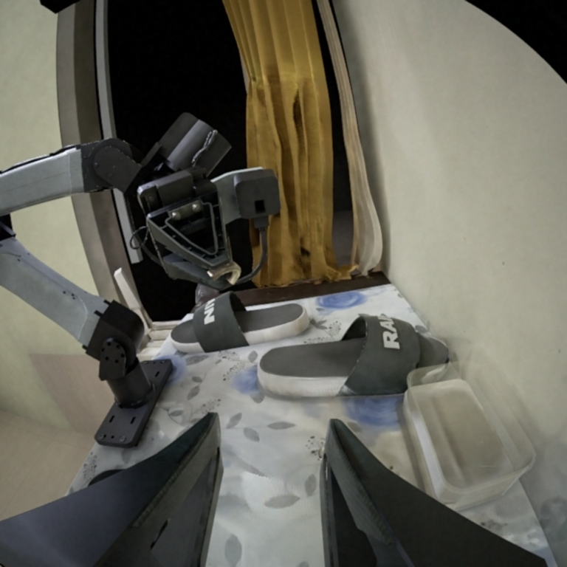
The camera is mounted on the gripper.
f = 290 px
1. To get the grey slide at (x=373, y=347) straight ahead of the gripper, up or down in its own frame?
Down.
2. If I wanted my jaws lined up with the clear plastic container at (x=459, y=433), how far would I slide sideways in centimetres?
Right: 18.8 centimetres.
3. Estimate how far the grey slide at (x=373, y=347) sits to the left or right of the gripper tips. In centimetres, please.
Right: 11.5 centimetres.
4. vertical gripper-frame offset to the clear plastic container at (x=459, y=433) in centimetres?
Down: 14.5 centimetres.
